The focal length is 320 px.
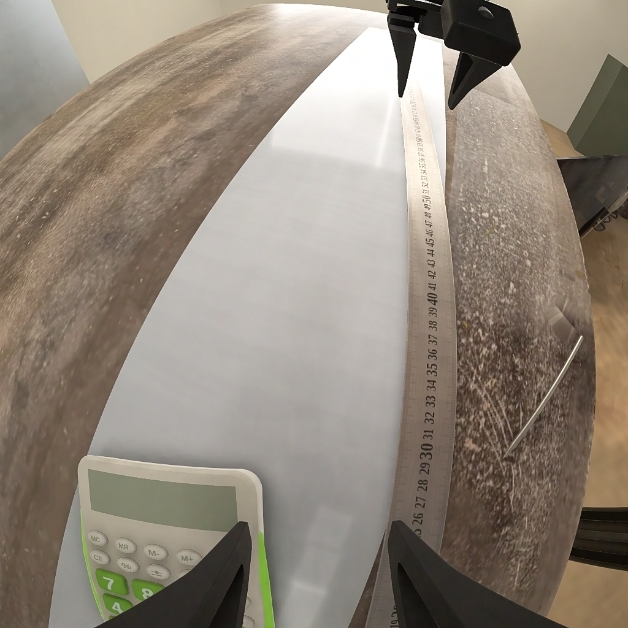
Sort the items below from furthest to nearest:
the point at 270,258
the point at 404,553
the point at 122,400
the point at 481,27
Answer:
the point at 270,258
the point at 122,400
the point at 481,27
the point at 404,553

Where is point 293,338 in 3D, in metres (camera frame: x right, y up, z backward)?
(-0.013, -0.015, -0.193)

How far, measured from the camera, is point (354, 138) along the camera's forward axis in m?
0.290

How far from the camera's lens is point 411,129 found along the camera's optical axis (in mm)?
302

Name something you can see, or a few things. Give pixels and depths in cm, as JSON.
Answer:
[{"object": "steel ruler", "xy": [433, 336], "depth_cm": 19.3}, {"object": "thin grey metal rod", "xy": [536, 414], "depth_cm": 16.8}]

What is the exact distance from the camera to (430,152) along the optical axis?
0.926 feet

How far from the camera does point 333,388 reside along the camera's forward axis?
0.179 meters

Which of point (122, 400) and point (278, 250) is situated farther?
point (278, 250)

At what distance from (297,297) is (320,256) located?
0.122 ft

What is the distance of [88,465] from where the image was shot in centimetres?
12.7

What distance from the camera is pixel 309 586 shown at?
127 mm

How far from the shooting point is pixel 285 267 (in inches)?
8.47

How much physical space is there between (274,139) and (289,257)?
15.5 cm

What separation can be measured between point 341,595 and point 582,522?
21.10 inches

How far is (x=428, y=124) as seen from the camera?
0.311 metres

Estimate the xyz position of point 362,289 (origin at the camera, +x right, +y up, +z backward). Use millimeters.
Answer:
(32, 16, -209)

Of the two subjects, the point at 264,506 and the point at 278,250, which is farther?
the point at 278,250

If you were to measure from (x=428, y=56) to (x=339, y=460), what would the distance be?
709mm
